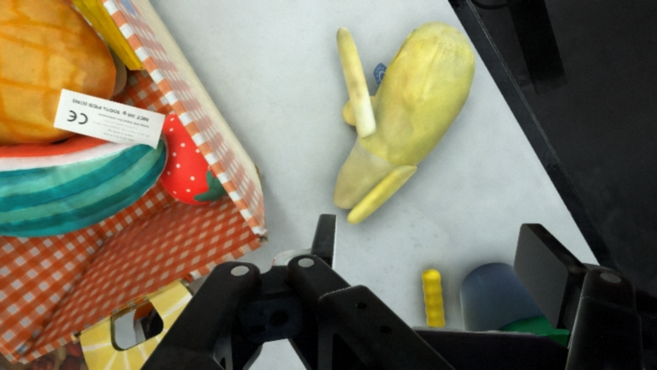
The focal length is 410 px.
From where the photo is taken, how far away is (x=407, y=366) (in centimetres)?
7.4

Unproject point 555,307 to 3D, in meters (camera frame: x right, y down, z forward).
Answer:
(0.072, 0.039, 0.129)

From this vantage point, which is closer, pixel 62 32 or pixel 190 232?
pixel 62 32

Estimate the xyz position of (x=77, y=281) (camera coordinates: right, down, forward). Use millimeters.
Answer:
(-176, 67, 284)

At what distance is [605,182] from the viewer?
3.870 ft

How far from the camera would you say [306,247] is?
0.318 metres

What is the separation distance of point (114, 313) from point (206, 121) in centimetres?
11.8

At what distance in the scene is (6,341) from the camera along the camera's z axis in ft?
0.779

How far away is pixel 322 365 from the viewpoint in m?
0.101

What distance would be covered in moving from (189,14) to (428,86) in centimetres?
16.2

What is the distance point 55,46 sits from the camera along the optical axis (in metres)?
0.196

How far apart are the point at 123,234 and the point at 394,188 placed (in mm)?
206

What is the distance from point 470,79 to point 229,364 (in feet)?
0.635

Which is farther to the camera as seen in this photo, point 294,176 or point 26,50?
point 294,176

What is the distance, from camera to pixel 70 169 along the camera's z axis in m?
0.203

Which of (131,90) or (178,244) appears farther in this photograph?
(131,90)

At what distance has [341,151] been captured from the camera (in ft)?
0.954

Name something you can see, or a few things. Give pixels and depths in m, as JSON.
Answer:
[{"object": "yellow toy fry", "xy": [436, 319], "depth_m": 0.321}, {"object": "banana plush toy", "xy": [396, 139], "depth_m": 0.233}]
